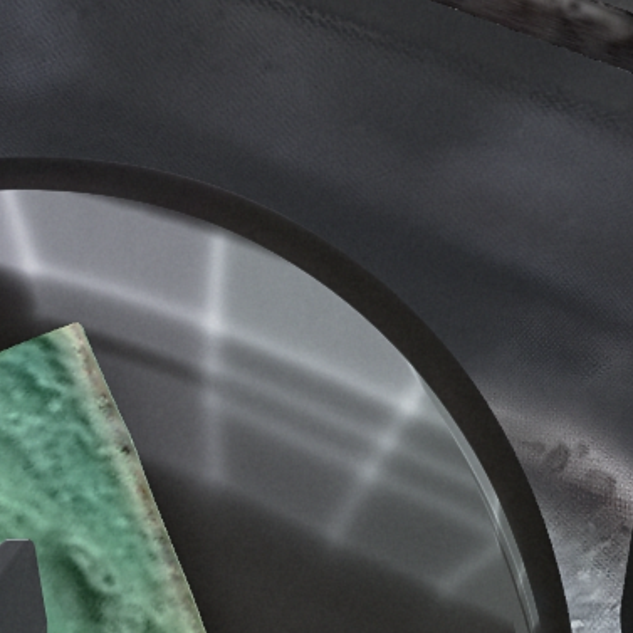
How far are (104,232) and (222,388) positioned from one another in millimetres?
44

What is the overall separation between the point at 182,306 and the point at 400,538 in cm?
6.6

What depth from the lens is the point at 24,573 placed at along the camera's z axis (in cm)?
10.8

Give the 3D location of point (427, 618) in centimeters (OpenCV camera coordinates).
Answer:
(2.1, 5.7, 20.3)

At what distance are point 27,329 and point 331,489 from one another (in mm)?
70

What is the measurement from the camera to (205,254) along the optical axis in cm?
22.8

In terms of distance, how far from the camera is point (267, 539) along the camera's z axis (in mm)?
204

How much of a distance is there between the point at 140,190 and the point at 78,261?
0.073ft

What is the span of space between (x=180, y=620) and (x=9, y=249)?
9.0 cm

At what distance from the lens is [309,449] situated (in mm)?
213

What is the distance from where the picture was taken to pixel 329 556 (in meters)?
0.205

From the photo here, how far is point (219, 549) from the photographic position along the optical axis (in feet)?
0.663

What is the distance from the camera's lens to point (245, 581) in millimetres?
200

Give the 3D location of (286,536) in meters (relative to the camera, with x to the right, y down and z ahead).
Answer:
(-0.006, 0.042, 0.205)

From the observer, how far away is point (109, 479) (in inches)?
7.27

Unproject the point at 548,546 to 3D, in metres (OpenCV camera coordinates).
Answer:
(0.048, 0.047, 0.218)

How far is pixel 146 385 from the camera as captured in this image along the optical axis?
0.213 meters
